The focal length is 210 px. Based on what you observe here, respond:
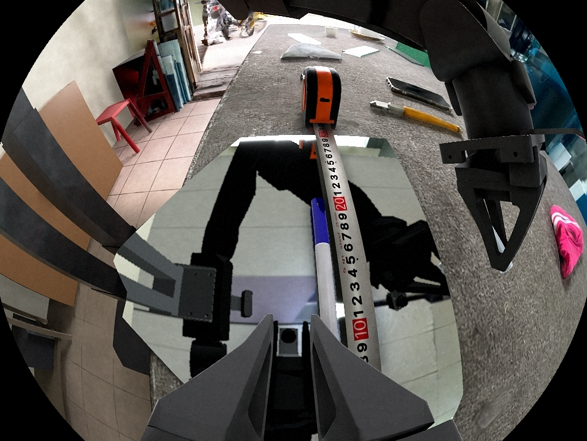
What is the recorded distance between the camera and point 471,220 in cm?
17.3

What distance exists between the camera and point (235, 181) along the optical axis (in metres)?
0.182

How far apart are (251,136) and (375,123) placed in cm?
16.7

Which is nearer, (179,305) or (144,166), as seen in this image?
(179,305)

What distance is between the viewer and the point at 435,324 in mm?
119

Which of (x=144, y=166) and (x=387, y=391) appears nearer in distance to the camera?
(x=387, y=391)

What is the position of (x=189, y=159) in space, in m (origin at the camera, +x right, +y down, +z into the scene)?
(-0.719, -0.418, 1.281)

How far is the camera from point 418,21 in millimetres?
82

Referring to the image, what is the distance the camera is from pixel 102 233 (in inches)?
10.25

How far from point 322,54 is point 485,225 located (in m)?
0.507

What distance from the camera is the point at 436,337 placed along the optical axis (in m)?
0.113

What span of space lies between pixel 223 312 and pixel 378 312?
0.344 ft

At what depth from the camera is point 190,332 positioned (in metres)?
0.115

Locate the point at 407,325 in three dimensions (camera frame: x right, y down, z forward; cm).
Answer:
(8.1, 7.5, 12.0)

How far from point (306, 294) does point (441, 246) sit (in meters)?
0.132

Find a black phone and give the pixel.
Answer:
(421, 97)

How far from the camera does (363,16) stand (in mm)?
113

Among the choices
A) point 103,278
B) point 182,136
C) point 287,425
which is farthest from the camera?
point 182,136

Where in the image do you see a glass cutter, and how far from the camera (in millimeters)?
(439, 122), 260 millimeters
